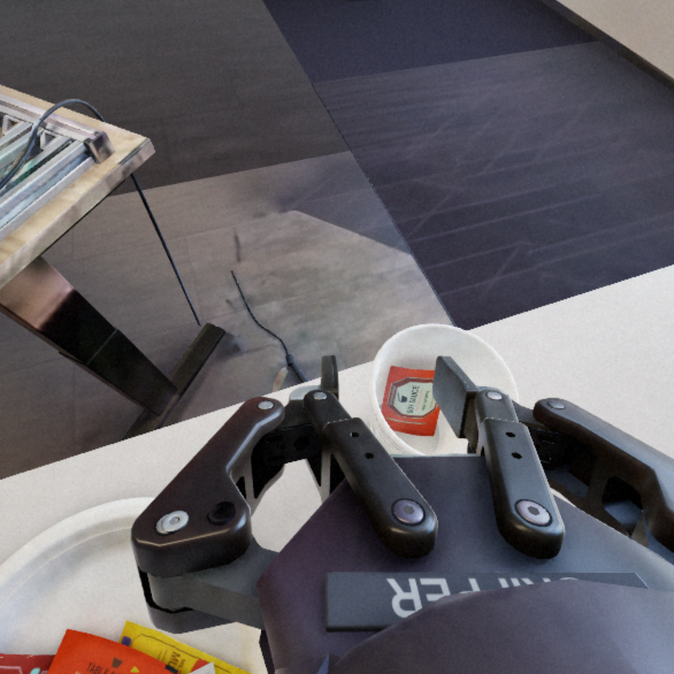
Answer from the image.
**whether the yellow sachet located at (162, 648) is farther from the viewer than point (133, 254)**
no

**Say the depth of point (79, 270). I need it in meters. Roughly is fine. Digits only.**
1.4

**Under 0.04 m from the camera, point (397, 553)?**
no

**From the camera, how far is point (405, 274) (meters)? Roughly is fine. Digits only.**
1.5

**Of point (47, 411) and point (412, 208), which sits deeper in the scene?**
point (412, 208)

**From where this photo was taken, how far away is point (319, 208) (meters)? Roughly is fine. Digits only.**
1.6

